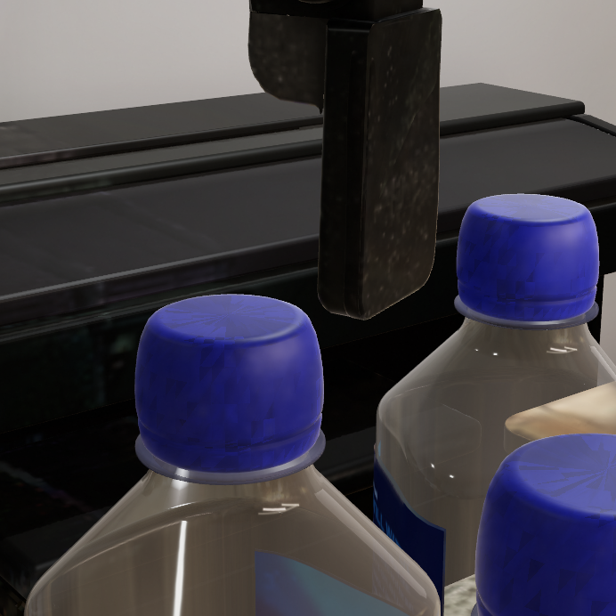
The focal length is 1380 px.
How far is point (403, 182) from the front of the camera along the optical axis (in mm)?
179

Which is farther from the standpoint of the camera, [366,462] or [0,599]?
[366,462]

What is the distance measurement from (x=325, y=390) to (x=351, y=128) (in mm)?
1501

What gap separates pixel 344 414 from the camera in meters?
1.59

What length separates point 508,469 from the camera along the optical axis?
171 millimetres

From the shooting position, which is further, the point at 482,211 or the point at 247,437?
the point at 482,211

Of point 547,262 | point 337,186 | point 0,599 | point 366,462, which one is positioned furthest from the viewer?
point 366,462

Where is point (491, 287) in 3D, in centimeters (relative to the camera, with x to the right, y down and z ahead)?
(3.9, -0.4, 29.2)

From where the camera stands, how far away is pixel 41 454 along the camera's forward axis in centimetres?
148.2

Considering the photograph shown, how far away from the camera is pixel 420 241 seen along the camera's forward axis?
187mm

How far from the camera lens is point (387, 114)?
0.17 meters

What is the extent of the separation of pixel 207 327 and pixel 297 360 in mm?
15

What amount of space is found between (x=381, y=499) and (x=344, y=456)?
116.1 centimetres

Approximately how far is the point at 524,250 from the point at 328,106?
0.13 meters

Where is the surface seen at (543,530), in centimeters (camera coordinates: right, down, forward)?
(2.8, 2.6, 16.1)

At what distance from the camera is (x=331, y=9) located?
0.17 meters

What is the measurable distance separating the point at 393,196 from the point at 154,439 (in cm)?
6.9

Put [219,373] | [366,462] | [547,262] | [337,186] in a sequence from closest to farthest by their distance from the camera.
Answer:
[337,186]
[219,373]
[547,262]
[366,462]

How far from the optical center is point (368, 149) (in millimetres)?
169

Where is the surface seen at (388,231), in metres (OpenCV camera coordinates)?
(0.010, -0.010, 0.178)

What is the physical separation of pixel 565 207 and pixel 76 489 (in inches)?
45.42

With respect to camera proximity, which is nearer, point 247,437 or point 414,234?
point 414,234

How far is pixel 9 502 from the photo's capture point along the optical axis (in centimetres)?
136.9
